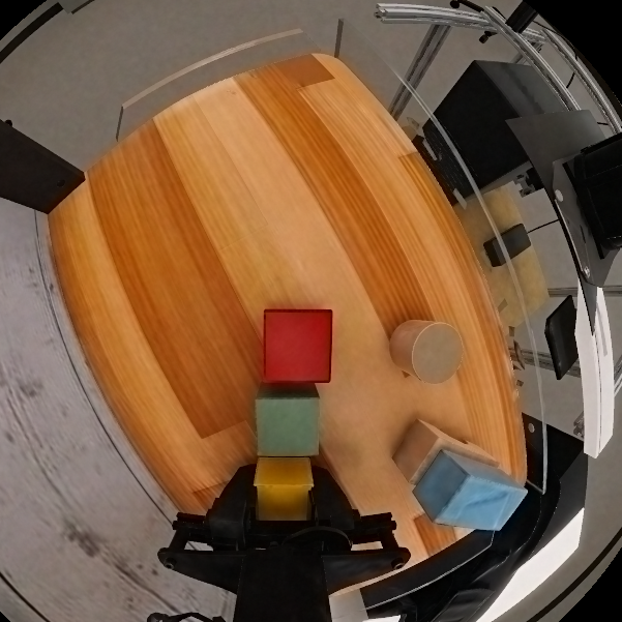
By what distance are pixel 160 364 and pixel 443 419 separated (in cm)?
17.2

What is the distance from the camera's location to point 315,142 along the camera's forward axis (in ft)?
0.472

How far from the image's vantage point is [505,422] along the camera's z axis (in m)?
0.157

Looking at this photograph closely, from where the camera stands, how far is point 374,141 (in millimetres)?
147

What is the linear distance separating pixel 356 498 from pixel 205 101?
0.275m

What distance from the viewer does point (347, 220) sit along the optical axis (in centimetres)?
14.5

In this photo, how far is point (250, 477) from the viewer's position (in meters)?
0.120

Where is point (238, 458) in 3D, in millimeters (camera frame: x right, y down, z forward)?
(-41, 86, 141)

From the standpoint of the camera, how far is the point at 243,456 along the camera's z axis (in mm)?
141

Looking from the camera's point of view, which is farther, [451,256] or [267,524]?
[451,256]

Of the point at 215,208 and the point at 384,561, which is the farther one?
the point at 215,208

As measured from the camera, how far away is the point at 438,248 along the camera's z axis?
150 millimetres

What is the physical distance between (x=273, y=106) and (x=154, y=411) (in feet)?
0.660

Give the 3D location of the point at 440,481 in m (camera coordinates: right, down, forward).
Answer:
(0.064, 0.079, 0.105)

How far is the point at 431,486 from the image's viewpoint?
0.108m

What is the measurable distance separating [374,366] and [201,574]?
0.434 ft

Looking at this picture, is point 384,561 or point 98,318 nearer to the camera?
point 384,561
